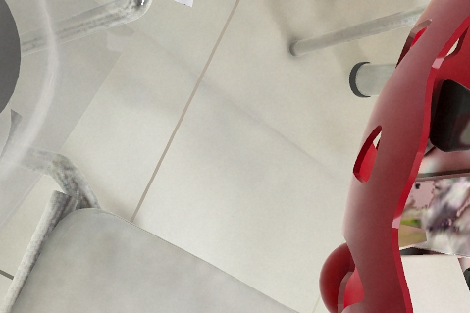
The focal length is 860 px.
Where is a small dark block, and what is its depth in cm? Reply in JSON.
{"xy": [449, 130], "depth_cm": 35.2}
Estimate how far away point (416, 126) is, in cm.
23.4
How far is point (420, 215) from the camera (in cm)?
34.9
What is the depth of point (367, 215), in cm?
24.9
